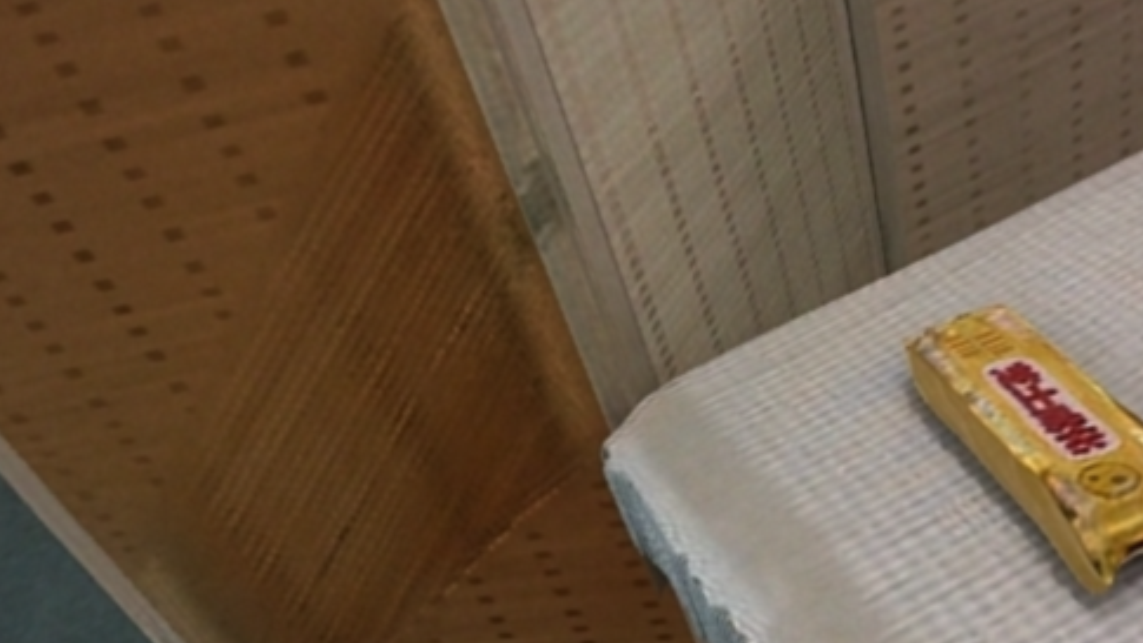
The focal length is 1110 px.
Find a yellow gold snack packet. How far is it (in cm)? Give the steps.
Position in the image: (1092, 519)
Edges: (1003, 485), (1109, 393)
Size in the image = sqrt((1109 - 1003)**2 + (485 - 393)**2) = 140 px
Actual size ~ 6.4 cm
Depth = focal length * actual size / size in the image = 1110 * 6.4 / 140 = 50.7 cm
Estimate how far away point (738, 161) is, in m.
0.832
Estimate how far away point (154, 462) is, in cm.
82.5
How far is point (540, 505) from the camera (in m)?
0.815
